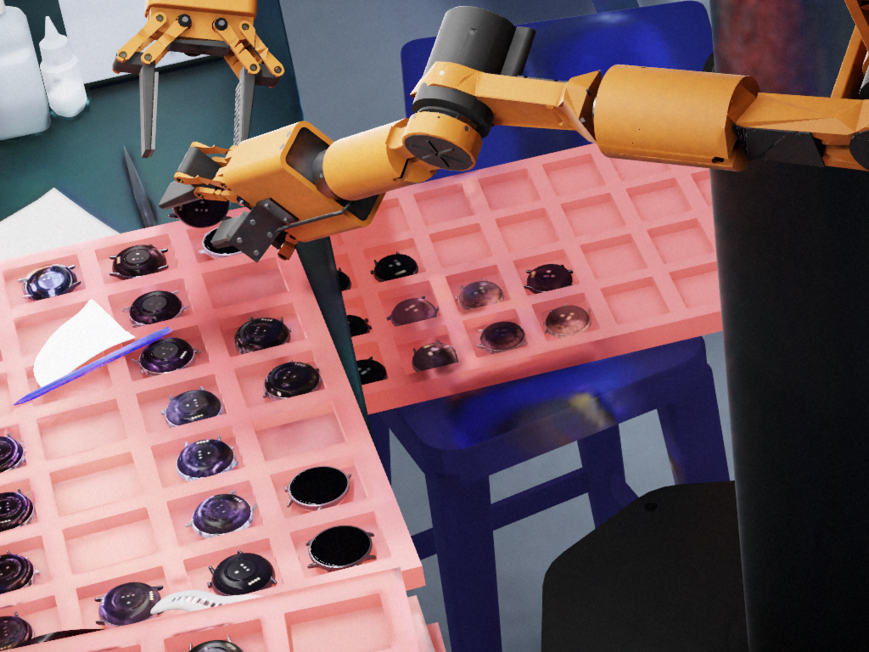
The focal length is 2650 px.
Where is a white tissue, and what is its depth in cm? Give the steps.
Pixel: (95, 327)
Edges: (34, 361), (112, 318)
Apparent span = sqrt((112 - 34)**2 + (361 - 318)**2) = 89 px
Physical span ~ 7.4 cm
Depth = focal length * physical span / apparent span = 2650 * 7.4 / 89 = 220.3 cm
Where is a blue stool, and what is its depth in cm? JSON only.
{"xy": [564, 412], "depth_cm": 242.9}
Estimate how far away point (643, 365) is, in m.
2.463
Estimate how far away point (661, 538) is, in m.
2.418
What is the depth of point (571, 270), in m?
2.568
